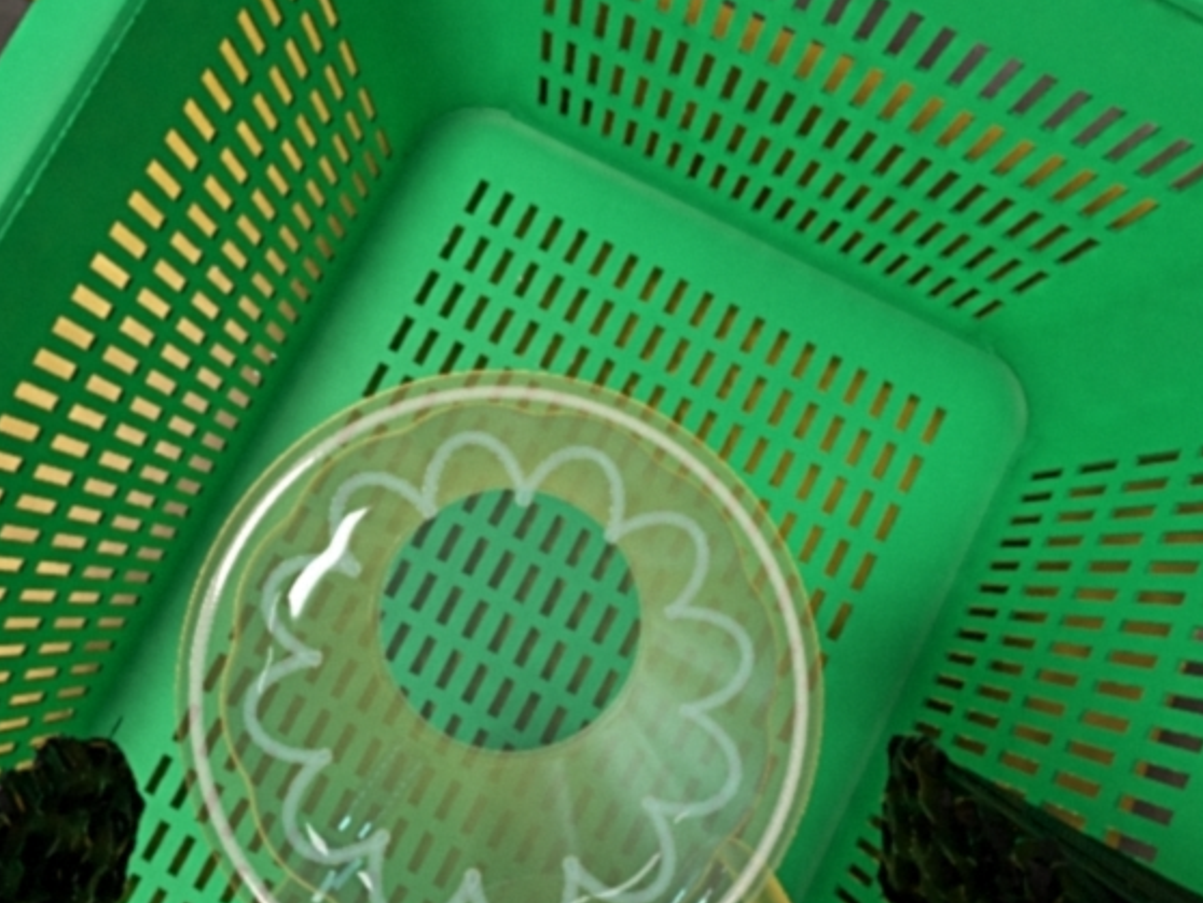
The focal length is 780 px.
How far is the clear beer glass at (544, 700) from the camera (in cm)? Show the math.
Real span ≈ 7.0 cm
Edge pixels: (176, 700), (821, 700)
Span in pixels = 821 - 176 = 645 px
Depth = focal length · real span / span in pixels = 780 · 7.0 / 645 = 8.5 cm
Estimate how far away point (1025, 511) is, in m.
0.21
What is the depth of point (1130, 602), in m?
0.17
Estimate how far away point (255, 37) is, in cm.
24.1
